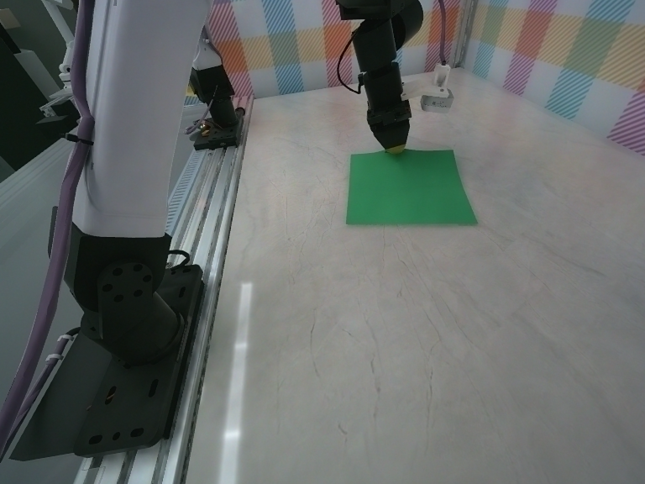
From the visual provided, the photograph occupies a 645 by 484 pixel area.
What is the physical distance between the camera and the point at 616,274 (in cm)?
31.9

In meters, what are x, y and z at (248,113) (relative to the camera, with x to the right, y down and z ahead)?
(-0.227, -0.391, 0.846)

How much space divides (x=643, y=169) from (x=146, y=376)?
0.757 meters

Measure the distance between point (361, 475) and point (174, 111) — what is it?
0.316m

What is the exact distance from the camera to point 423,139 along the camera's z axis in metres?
0.606

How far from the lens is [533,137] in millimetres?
560

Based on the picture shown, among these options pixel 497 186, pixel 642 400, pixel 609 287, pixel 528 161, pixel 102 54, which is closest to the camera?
pixel 102 54

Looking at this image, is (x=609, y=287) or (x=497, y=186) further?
(x=497, y=186)

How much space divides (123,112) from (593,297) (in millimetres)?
469

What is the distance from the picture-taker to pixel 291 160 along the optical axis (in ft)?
1.966

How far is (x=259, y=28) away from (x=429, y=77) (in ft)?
1.832

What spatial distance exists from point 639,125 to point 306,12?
0.860 meters

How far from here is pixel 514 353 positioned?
0.270 metres

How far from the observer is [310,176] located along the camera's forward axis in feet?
1.786

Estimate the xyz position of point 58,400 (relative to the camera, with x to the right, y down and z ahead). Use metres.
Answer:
(-0.256, 0.154, 0.269)

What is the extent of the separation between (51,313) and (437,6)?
117.4 cm

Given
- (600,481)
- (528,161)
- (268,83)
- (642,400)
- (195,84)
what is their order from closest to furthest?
(600,481) → (642,400) → (528,161) → (195,84) → (268,83)

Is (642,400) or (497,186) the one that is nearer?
(642,400)

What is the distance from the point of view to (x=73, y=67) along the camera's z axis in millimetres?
184

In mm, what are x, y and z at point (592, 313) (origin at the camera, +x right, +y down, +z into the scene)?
(283, 74, 290)

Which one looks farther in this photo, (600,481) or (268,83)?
(268,83)

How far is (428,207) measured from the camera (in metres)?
0.436

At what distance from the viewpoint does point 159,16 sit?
179 millimetres
